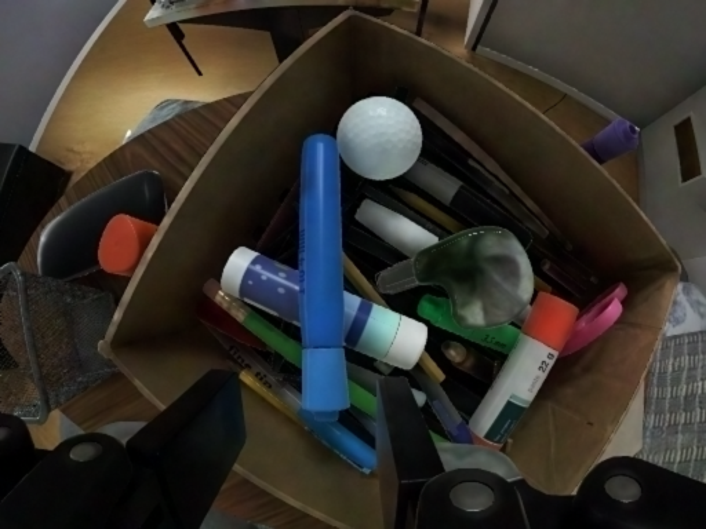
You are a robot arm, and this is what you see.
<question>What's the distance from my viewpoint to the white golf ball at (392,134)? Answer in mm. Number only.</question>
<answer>129</answer>
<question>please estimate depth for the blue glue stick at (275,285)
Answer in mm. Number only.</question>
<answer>131</answer>
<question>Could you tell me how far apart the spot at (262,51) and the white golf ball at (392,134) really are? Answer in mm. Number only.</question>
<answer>1586</answer>
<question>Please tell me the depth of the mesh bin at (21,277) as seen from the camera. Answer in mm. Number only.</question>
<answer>110</answer>
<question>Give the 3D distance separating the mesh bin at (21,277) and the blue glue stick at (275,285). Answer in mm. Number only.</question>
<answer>159</answer>
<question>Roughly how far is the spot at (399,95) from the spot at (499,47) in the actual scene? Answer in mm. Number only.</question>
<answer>1589</answer>
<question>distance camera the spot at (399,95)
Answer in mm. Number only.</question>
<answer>149</answer>
